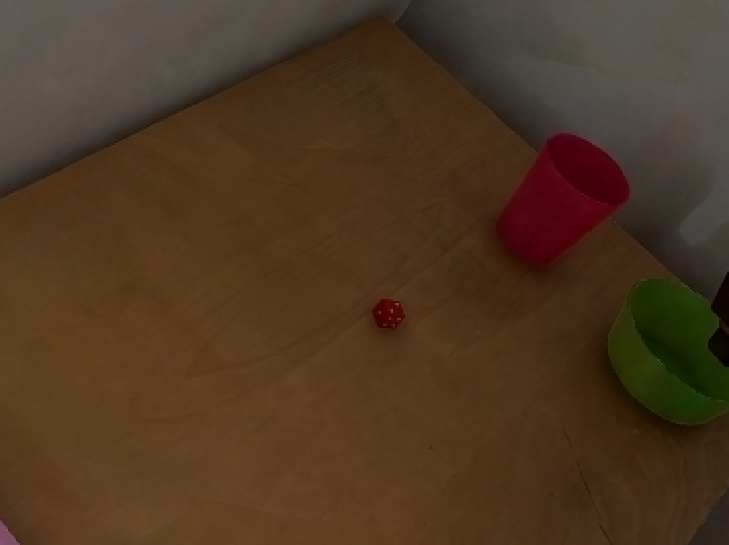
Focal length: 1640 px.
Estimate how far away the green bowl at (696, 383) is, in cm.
118.7
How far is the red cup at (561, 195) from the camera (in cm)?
130.0
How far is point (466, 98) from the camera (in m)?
1.434
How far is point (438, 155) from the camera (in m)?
1.352
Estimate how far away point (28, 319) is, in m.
1.015
